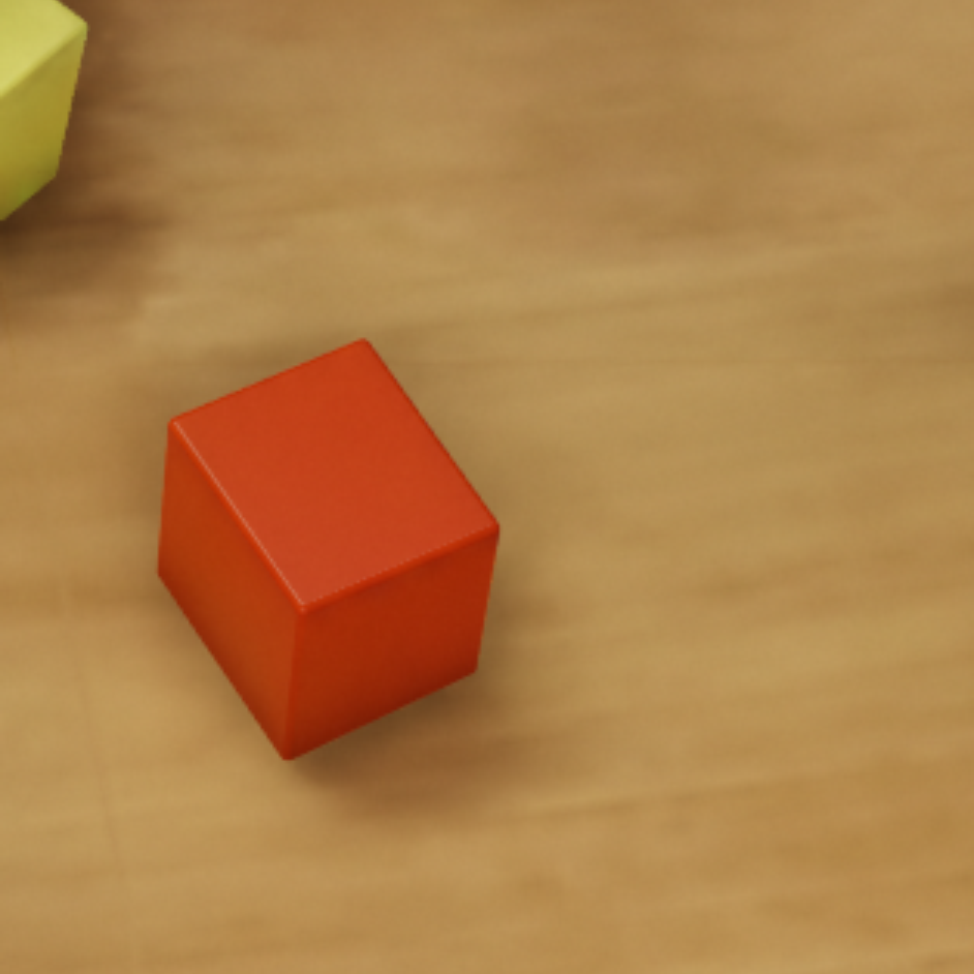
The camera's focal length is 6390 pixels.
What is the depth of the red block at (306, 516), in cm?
80.3
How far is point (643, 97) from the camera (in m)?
0.851
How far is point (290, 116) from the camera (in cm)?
84.0
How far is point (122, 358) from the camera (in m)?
0.814
